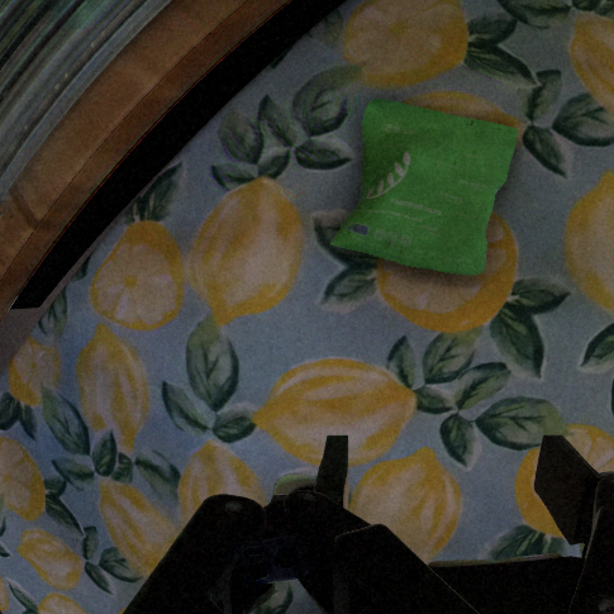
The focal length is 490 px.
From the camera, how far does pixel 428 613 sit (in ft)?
0.21

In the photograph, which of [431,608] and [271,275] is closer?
[431,608]

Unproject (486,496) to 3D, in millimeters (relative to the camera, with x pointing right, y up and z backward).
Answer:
(107, -114, -263)

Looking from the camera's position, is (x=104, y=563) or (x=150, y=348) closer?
(x=150, y=348)

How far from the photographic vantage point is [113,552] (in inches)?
13.10

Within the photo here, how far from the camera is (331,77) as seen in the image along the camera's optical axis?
0.28 m

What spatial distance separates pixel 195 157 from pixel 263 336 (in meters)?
0.12

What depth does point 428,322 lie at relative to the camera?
0.27 m

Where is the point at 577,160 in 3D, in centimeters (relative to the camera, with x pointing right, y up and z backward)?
(15.4, 8.7, -24.3)

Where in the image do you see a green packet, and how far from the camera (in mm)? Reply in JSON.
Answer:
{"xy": [442, 217], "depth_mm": 247}

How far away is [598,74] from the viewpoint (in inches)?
9.22

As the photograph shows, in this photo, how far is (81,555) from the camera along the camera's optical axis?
1.122 feet

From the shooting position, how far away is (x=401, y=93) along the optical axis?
0.27 m

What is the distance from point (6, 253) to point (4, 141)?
0.07 m

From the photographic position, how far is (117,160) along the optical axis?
268mm

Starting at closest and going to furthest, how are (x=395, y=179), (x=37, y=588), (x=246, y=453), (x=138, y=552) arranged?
(x=395, y=179) < (x=246, y=453) < (x=138, y=552) < (x=37, y=588)

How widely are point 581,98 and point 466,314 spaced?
148 mm

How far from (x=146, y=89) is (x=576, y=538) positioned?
0.900 feet
